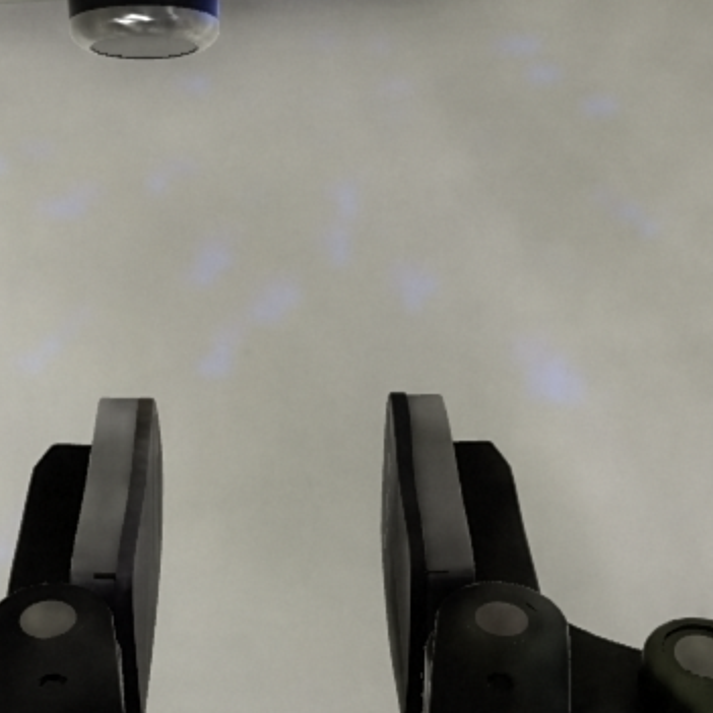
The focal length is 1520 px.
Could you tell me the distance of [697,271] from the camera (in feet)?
0.984

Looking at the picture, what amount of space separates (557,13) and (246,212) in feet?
0.237

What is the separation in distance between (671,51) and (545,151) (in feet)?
0.098

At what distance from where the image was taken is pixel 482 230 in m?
0.304

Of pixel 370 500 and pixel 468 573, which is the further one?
pixel 370 500

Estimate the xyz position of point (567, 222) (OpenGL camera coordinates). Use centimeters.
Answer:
(4.1, 2.6, -30.2)

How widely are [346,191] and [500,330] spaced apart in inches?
1.63

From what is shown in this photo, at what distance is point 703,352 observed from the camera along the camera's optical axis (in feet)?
0.988

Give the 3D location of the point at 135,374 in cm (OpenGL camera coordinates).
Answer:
(-4.6, -0.4, -31.4)

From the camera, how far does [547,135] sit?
301 millimetres

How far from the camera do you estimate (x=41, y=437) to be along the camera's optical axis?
1.043 ft

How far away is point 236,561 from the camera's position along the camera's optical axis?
31.5cm

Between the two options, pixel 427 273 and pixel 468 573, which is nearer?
pixel 468 573

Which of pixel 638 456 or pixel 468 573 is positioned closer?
pixel 468 573

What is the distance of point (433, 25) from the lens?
30.2 cm

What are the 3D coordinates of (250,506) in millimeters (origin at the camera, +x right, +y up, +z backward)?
(-22, -31, -314)

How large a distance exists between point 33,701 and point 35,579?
23 mm

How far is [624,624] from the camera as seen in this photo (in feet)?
1.007

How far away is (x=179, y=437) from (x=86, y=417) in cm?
2.0

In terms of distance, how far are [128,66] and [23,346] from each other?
6.2cm

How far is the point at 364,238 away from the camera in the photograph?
0.307 metres
